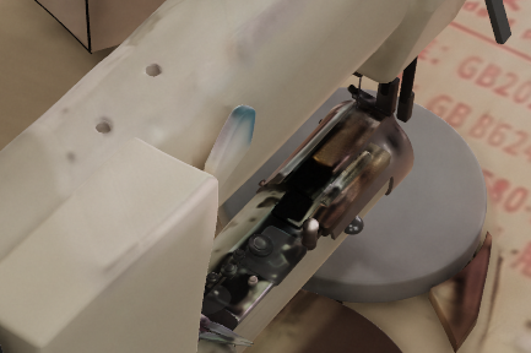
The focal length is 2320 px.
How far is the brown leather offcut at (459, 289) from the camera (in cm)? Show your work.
Physical span ~ 3.1 cm
Edge pixels: (437, 285), (482, 294)
Apparent span = sqrt((482 - 437)**2 + (294 - 285)**2) = 46 px
Depth = focal length * physical span / apparent span = 2320 * 3.1 / 46 = 156.3 cm
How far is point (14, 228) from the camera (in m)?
1.09
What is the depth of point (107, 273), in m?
1.07
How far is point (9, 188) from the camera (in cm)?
110.4
